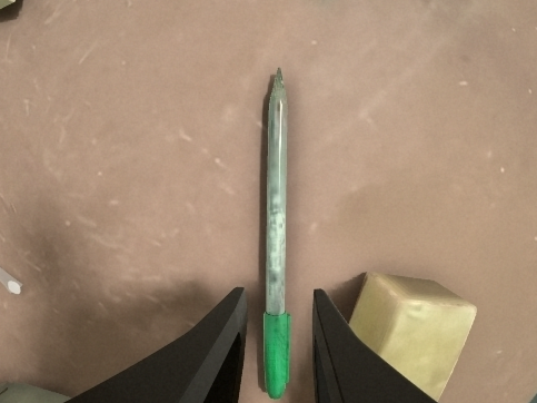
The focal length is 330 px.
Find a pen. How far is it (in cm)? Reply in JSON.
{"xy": [277, 105], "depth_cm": 12.8}
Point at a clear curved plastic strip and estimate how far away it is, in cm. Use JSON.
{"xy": [7, 279], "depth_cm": 12.1}
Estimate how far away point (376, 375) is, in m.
0.049
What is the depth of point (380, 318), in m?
0.104
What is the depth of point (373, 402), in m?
0.041
